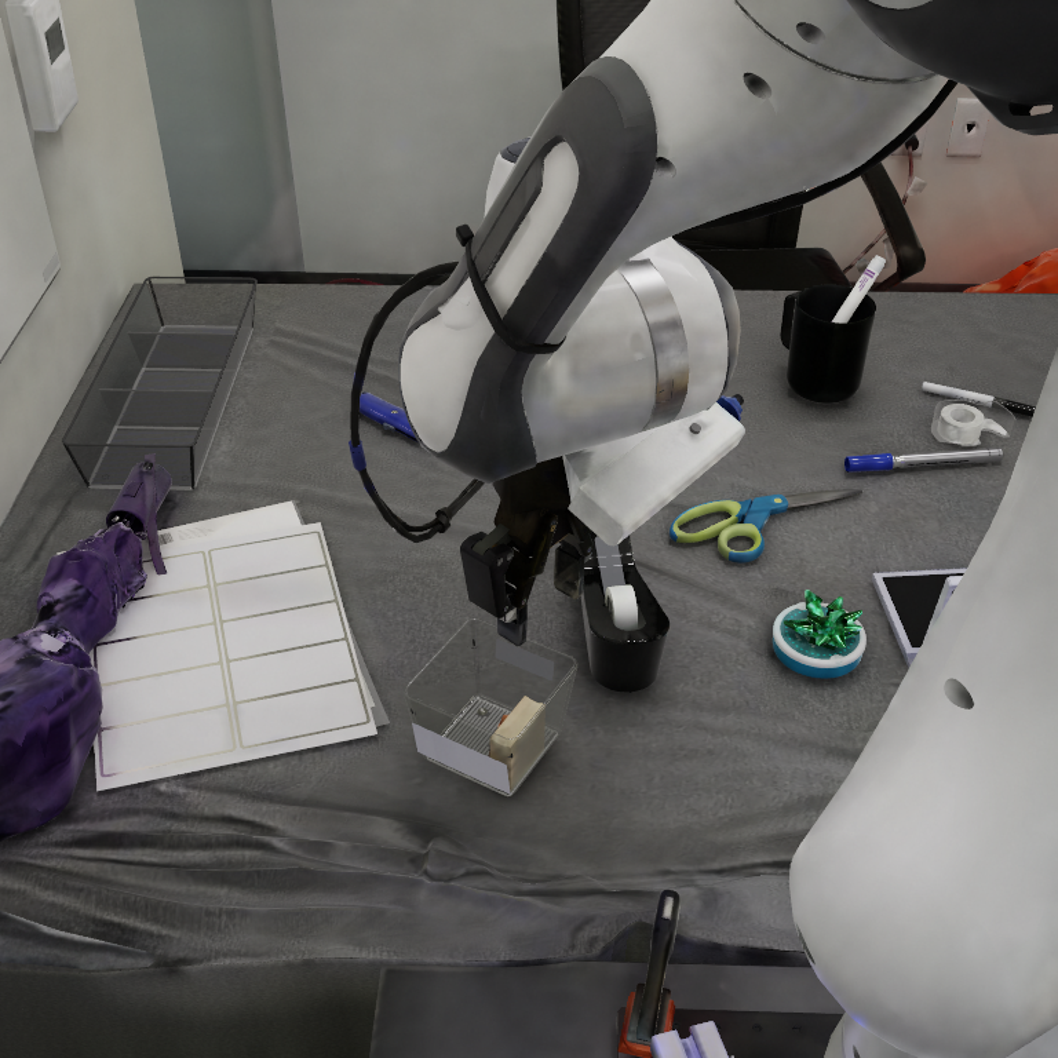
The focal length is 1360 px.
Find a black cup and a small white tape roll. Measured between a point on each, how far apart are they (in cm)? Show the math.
Black cup: at (831, 349), depth: about 139.0 cm
Small white tape roll: at (955, 429), depth: about 137.7 cm
Difference in the image plane: about 14.8 cm
Depth difference = 139.0 - 137.7 = 1.3 cm
Straight-line distance = sqrt(difference in the image plane^2 + depth difference^2) = sqrt(14.8^2 + 1.3^2) = 14.9 cm
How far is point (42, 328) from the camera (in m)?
1.371
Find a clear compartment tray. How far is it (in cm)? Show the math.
Position in the image: (156, 391)
Edges: (103, 358), (225, 402)
Apparent size = sqrt((225 - 103)^2 + (402 - 358)^2) = 130 px
Physical size: about 13.1 cm
Distance from the camera = focal length * physical size / apparent size = 1360 * 13.1 / 130 = 137.0 cm
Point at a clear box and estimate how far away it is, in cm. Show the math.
Position in the image: (471, 674)
Edges: (418, 671), (559, 735)
Apparent size = sqrt((559 - 418)^2 + (735 - 671)^2) = 155 px
Physical size: about 12.2 cm
Distance from the camera = focal length * physical size / apparent size = 1360 * 12.2 / 155 = 107.0 cm
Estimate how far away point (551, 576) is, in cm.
122.5
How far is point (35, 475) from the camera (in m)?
1.342
